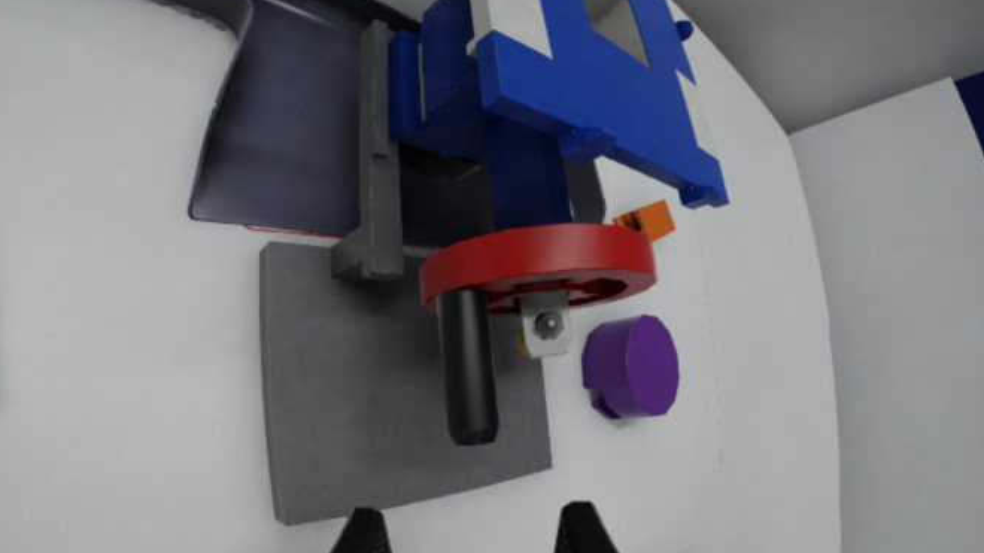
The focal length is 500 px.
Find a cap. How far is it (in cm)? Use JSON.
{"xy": [647, 382], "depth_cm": 26.4}
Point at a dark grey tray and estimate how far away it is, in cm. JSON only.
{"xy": [287, 8], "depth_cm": 19.3}
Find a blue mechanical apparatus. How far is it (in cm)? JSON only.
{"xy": [515, 93], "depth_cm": 9.2}
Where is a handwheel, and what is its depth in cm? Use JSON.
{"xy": [470, 392], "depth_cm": 12.3}
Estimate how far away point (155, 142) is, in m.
0.152
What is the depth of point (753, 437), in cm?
43.7
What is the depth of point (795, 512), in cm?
50.8
